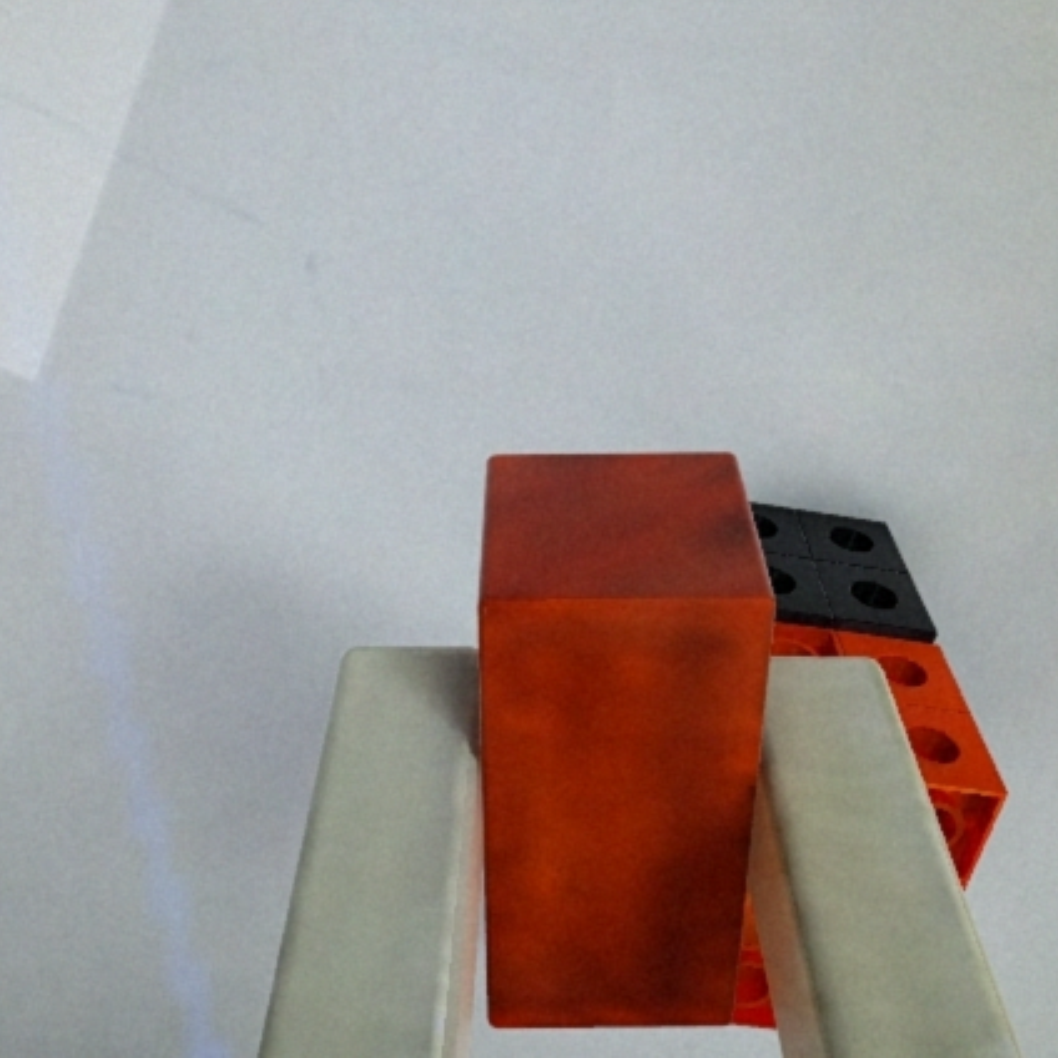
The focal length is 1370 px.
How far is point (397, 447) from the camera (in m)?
0.265
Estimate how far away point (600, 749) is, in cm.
13.7
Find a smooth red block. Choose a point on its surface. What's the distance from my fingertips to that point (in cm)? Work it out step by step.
Where the fingertips would meet: pixel (608, 697), depth: about 16.2 cm
Smooth red block: pixel (587, 674), depth: about 13.2 cm
Forward = object depth - fingertip depth = 13.2 - 16.2 = -3.0 cm
Right of the fingertips: about -0.4 cm
Down from the fingertips: about -0.7 cm
Straight-line distance = sqrt(forward^2 + right^2 + down^2) = sqrt((-3.0)^2 + (-0.4)^2 + (-0.7)^2) = 3.1 cm
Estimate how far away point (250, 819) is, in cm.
30.9
